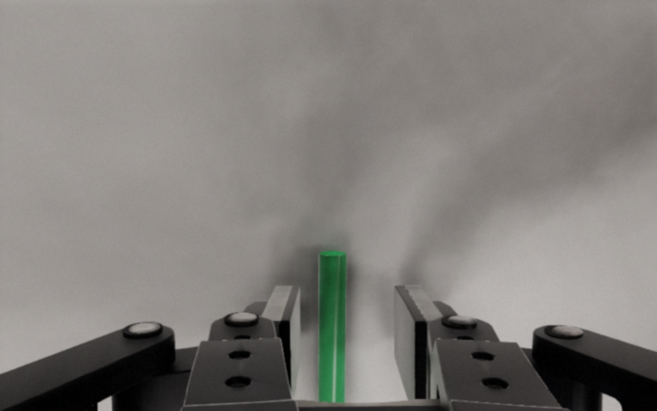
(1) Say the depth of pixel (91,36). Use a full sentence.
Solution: From the viewpoint of this photo, pixel (91,36) is 14.5 centimetres away.
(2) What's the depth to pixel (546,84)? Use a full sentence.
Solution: From the viewpoint of this photo, pixel (546,84) is 14.7 centimetres away.
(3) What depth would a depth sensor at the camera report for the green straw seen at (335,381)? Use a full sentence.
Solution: Seen from the camera, the green straw seen at (335,381) lies at a depth of 14.6 centimetres.
